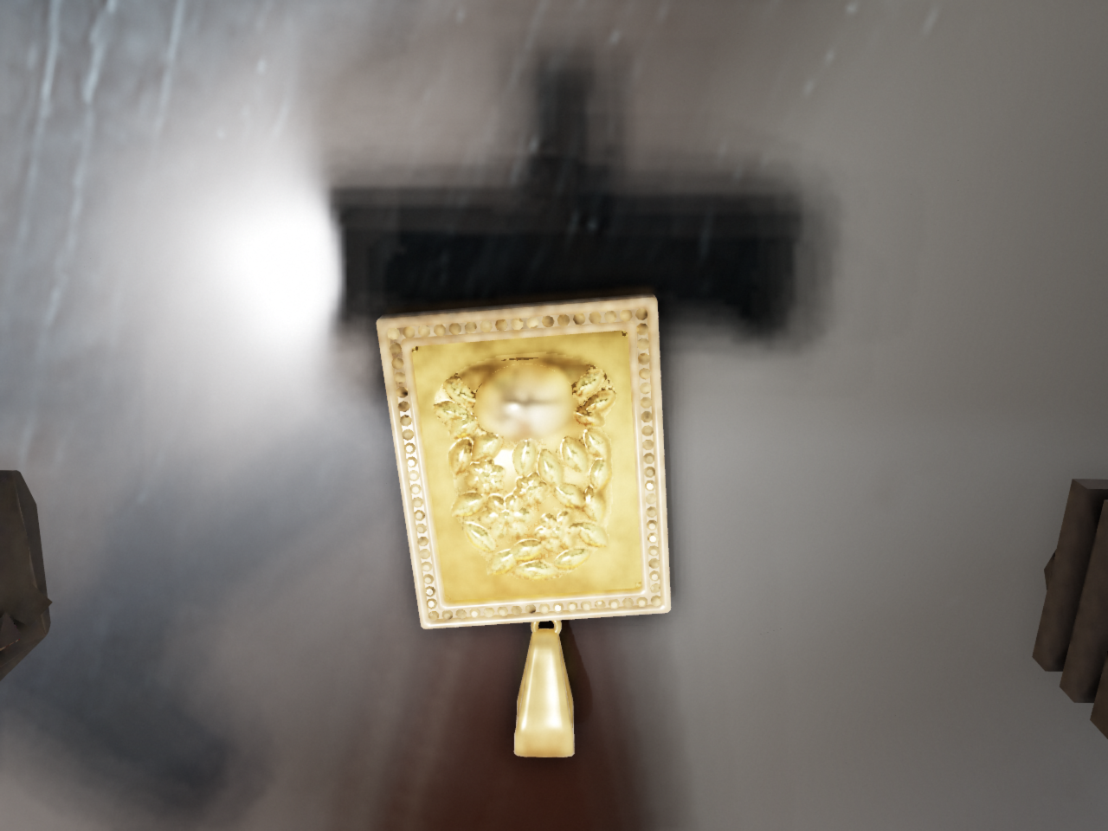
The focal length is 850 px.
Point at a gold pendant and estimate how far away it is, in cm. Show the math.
Location: (514, 436)
Edge pixels: (516, 303), (552, 757)
Apparent size = sqrt((552 - 516)^2 + (757 - 303)^2) = 455 px
True size ≈ 6.8 cm
Depth = focal length * true size / apparent size = 850 * 6.8 / 455 = 12.7 cm
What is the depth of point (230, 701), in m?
0.138
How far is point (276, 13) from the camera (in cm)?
10.6
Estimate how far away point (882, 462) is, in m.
0.124
